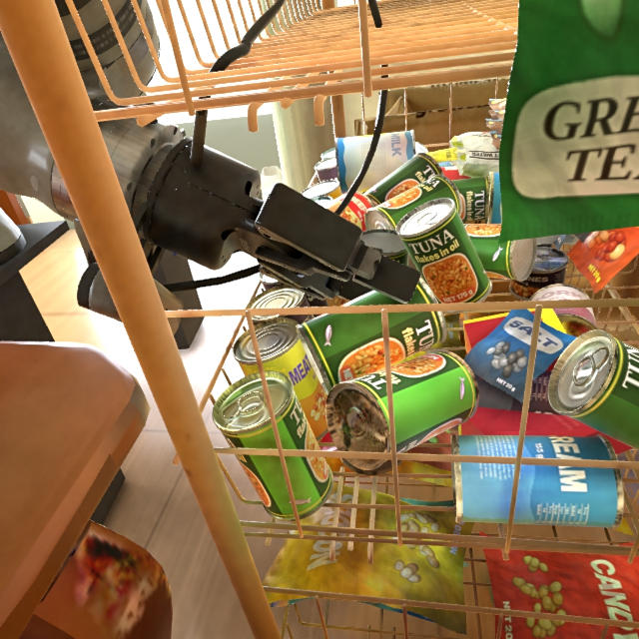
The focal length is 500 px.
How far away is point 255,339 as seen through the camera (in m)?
0.235

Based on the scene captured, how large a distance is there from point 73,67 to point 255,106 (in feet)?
0.206

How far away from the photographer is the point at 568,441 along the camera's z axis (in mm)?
291

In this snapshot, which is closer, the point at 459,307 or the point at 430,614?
the point at 459,307

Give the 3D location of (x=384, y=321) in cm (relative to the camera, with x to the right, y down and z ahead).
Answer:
(2.9, 0.1, 21.6)

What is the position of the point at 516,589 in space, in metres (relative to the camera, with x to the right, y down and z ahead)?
(0.190, 0.260, 0.477)

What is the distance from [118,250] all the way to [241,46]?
133mm

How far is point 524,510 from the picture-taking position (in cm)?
28.2

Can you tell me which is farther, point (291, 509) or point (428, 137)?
point (428, 137)

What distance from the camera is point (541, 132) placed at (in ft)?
0.514

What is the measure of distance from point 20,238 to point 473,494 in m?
0.526

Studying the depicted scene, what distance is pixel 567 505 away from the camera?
27.6 cm

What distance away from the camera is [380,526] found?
1.570 feet

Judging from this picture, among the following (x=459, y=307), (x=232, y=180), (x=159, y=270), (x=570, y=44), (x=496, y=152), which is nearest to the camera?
(x=570, y=44)

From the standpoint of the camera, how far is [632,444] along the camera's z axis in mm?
280

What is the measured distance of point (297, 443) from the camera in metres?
0.307

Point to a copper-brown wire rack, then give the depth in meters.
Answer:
(165, 371), 0.235 meters

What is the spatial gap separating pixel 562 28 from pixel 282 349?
25.3 centimetres
